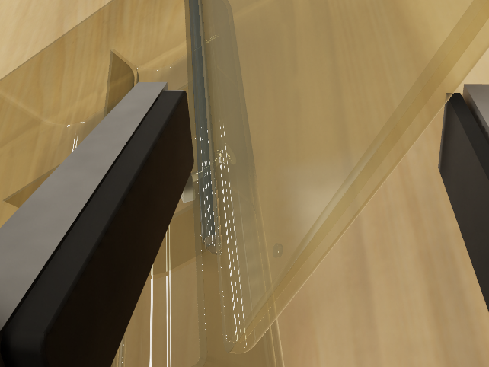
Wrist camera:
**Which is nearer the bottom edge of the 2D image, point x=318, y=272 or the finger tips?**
point x=318, y=272

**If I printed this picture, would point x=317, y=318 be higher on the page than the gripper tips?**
no

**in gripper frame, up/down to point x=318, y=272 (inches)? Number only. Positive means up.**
-3.2

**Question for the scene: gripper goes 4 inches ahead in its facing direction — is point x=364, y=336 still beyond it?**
no

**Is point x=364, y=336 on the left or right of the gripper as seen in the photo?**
right

